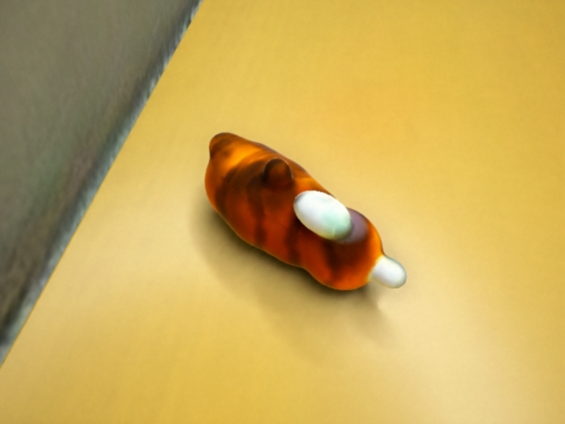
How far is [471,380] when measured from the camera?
0.412 feet

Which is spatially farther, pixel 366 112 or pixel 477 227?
pixel 366 112

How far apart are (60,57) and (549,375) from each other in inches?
7.33

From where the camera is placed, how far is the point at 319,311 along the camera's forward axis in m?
0.14

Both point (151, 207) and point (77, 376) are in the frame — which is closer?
point (77, 376)

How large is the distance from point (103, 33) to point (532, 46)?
0.711ft

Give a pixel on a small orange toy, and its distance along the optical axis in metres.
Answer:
[343,258], 0.124 metres

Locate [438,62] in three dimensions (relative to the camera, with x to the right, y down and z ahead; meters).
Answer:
(0.081, -0.078, 0.228)

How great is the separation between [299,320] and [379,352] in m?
0.03

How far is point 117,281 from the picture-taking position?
5.84 inches

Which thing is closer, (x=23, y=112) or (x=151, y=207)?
(x=23, y=112)

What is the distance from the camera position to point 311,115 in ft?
0.66

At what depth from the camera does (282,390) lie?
0.12 meters

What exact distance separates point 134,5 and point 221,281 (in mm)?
140

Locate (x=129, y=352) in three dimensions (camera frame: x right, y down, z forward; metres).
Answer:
(-0.046, 0.042, 0.133)

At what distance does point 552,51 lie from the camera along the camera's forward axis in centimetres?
23.3

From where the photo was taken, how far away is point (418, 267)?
0.491ft

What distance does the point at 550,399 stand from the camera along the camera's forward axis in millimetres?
122
